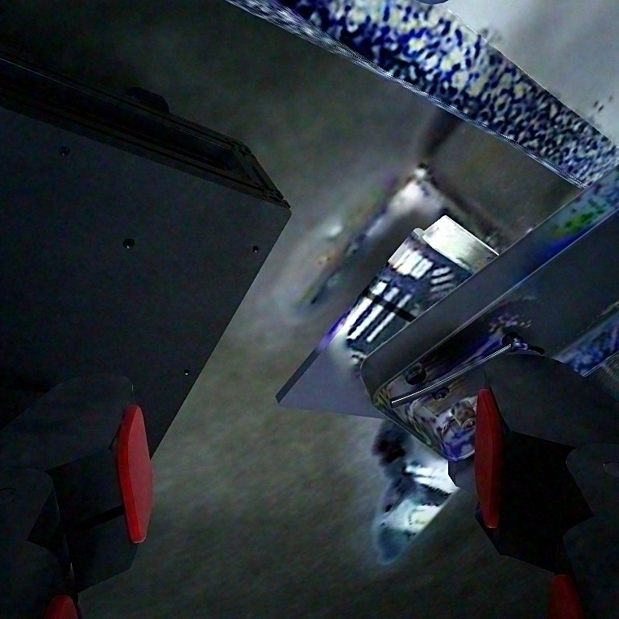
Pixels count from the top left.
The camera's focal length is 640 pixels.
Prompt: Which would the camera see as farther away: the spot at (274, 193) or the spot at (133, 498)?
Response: the spot at (274, 193)

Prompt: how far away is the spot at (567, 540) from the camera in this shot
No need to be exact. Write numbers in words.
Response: twelve centimetres

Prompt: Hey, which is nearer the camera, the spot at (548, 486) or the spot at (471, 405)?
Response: the spot at (548, 486)

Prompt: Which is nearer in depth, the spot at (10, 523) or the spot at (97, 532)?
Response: the spot at (10, 523)

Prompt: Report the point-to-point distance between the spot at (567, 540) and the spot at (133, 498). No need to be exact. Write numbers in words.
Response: eleven centimetres

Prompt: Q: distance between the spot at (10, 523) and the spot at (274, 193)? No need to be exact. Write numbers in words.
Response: sixty-five centimetres

